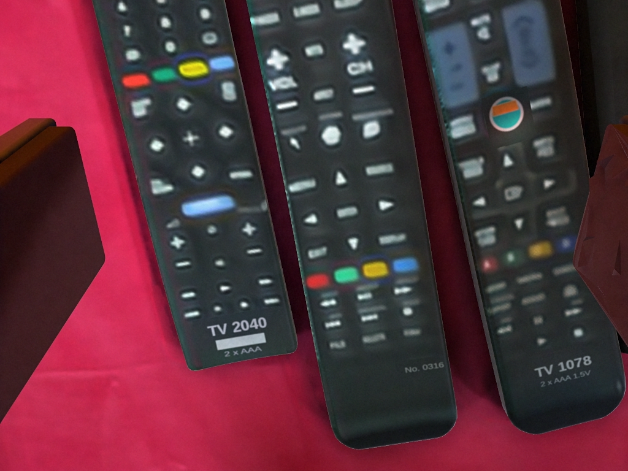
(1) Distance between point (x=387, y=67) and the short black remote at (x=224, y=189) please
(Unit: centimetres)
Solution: About 6.8 centimetres.
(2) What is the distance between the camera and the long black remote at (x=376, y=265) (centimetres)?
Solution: Roughly 19.4 centimetres.
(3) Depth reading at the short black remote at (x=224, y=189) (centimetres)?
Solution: 19.4 centimetres from the camera.
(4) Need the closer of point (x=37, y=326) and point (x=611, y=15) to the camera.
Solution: Point (x=37, y=326) is closest.
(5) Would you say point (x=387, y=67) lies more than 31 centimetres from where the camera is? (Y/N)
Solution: N
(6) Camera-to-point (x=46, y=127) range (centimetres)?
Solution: Looks like 7.2 centimetres.
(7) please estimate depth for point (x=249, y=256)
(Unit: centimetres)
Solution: About 19.8 centimetres from the camera.
